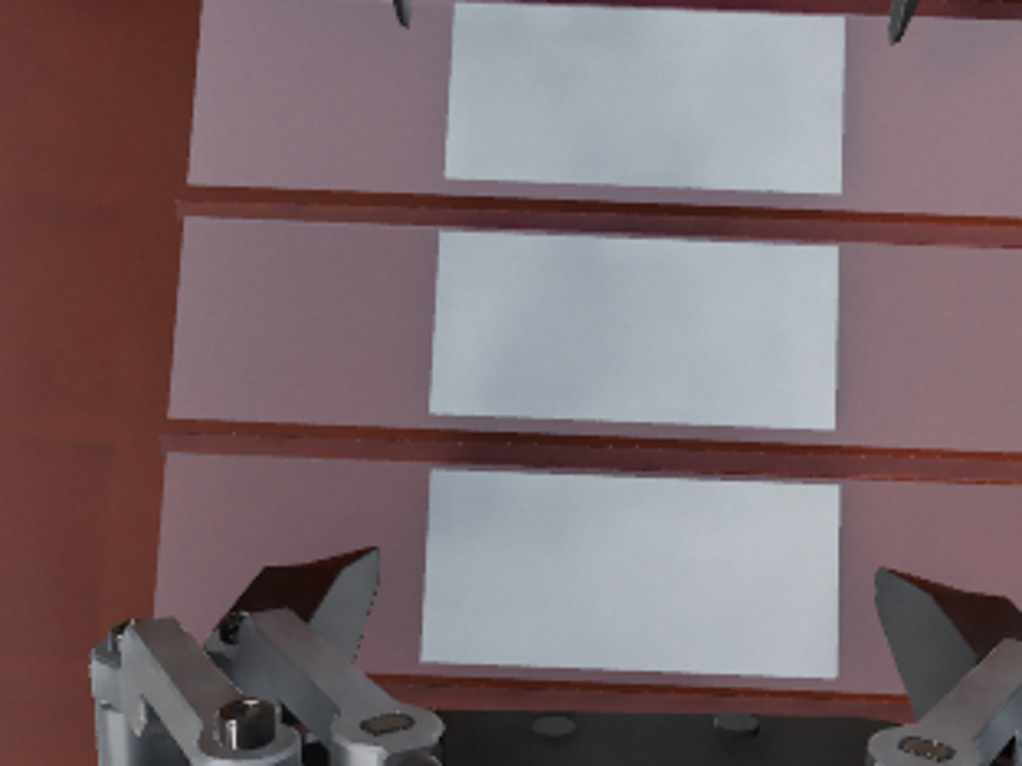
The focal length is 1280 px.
The estimated width of the white strip at pixel (617, 106) is 3.5 centimeters.
distance from the white strip at pixel (617, 106) to the translucent film at pixel (355, 345) is roughly 6.8 centimeters
Measured end to end, the white strip at pixel (617, 106) is approximately 7.6 centimeters.
